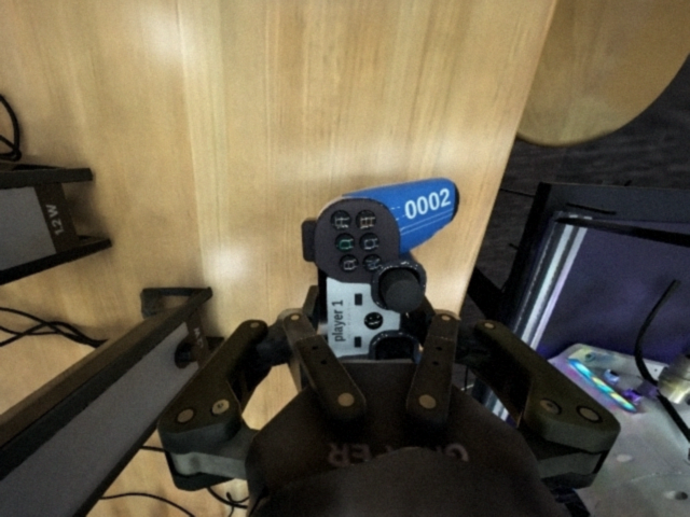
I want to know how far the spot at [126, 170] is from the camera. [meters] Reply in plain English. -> 0.206 m from the camera.
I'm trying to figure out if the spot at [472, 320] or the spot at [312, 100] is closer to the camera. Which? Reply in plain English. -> The spot at [312, 100] is closest.
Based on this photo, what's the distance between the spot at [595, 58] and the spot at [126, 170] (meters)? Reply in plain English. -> Looks like 0.661 m.
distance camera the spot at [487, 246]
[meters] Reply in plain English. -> 1.234 m from the camera.
